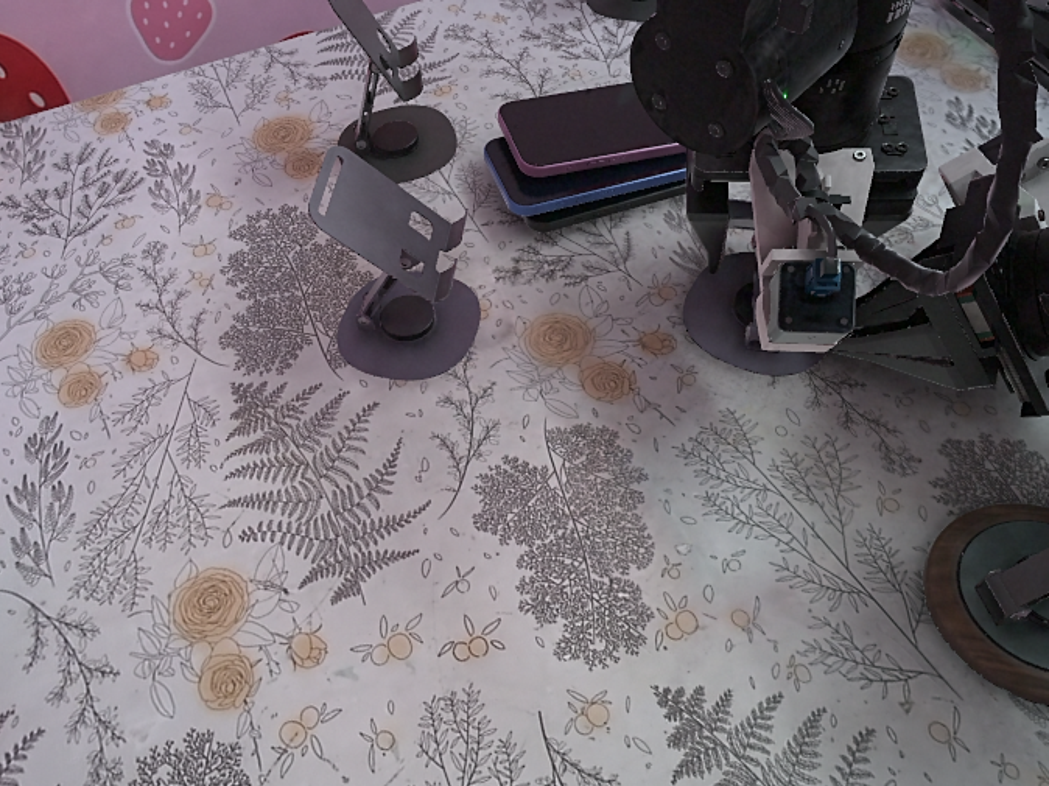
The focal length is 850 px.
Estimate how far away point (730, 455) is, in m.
0.436
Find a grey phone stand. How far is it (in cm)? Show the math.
Location: (388, 308)
Edge pixels: (383, 174), (409, 381)
Span in pixels = sqrt((409 - 383)^2 + (381 - 174)^2) = 209 px
Physical span: about 11.3 cm
Distance = focal length * physical span / span in pixels = 850 * 11.3 / 209 = 46.0 cm
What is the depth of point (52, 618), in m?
0.428
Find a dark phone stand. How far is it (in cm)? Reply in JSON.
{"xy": [385, 143], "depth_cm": 59.0}
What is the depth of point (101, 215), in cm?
59.4
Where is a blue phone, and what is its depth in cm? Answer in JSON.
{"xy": [509, 178], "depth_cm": 53.2}
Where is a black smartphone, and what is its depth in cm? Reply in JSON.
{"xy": [536, 224], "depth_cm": 52.7}
